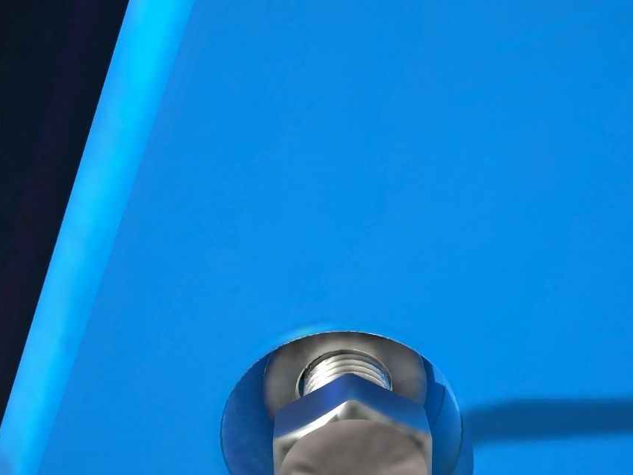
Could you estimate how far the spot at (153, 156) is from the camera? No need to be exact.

About 10 cm from the camera.

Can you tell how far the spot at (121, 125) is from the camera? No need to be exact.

Approximately 10 cm.

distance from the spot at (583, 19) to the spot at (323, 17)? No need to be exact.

roughly 3 cm

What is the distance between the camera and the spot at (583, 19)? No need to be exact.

Close to 9 cm.

